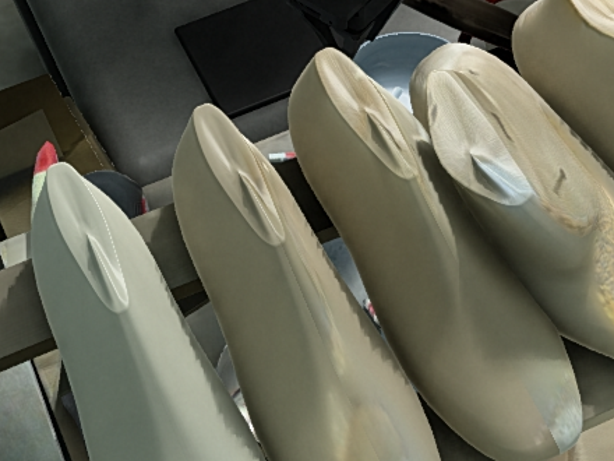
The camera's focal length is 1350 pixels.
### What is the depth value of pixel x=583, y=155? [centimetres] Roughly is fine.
74 cm

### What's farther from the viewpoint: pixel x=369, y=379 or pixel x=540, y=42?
pixel x=540, y=42

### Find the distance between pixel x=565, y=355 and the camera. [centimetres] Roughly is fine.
70 cm

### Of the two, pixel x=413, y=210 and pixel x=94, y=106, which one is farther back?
pixel x=94, y=106

